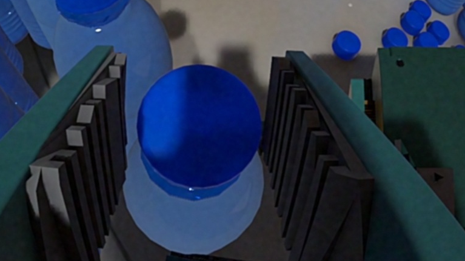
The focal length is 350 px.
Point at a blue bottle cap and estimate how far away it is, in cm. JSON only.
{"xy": [222, 136], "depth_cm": 7.5}
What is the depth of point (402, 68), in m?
0.143
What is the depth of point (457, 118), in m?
0.122
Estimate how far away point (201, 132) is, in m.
0.075
